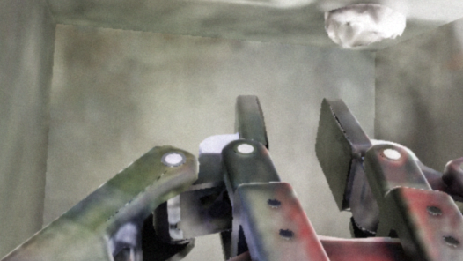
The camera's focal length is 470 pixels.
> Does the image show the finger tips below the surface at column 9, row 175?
No.
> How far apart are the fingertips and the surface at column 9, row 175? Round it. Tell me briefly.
Around 0.12 metres, I'd say.
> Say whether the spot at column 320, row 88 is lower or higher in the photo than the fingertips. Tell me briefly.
The spot at column 320, row 88 is higher in the photo.
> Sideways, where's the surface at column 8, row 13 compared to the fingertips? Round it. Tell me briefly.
Around 0.11 metres left.
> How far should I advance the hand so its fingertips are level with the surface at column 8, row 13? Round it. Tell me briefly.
0.03 metres from the fingertips.
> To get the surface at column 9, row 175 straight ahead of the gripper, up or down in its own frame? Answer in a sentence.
It's down.
